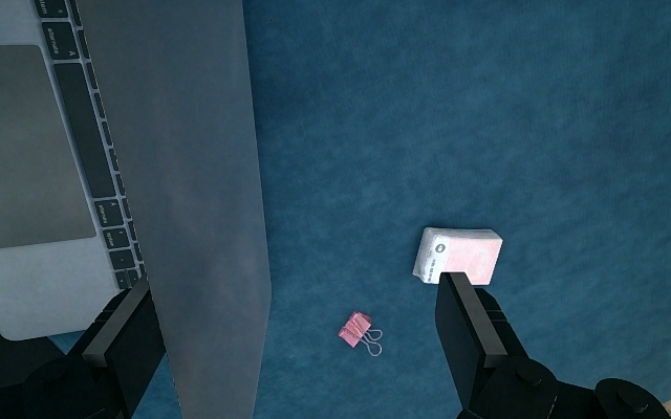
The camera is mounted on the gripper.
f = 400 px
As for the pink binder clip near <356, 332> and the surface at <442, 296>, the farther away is the pink binder clip near <356, 332>.
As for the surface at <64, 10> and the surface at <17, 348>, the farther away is the surface at <17, 348>.
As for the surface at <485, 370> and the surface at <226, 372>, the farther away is the surface at <226, 372>.
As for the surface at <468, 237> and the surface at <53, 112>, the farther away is the surface at <468, 237>.
